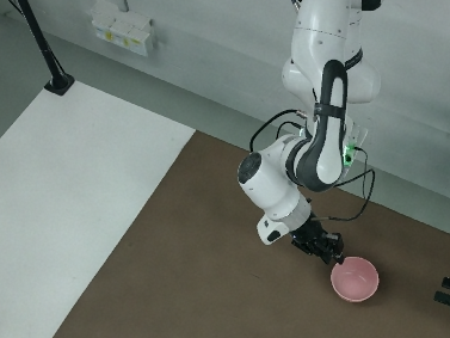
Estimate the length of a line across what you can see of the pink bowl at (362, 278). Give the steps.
Real size: about 11.8 cm
Opposite edges: (331, 279), (378, 279)
Size in the image = 378 - 331 = 47 px
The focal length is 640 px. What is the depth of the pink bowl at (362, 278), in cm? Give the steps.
Depth = focal length * real size / size in the image = 640 * 11.8 / 47 = 160.7 cm
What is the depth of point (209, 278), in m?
1.643
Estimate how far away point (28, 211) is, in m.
1.704
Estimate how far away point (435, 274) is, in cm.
168.3
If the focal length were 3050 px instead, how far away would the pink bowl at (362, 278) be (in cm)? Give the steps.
Depth = focal length * real size / size in the image = 3050 * 11.8 / 47 = 765.7 cm
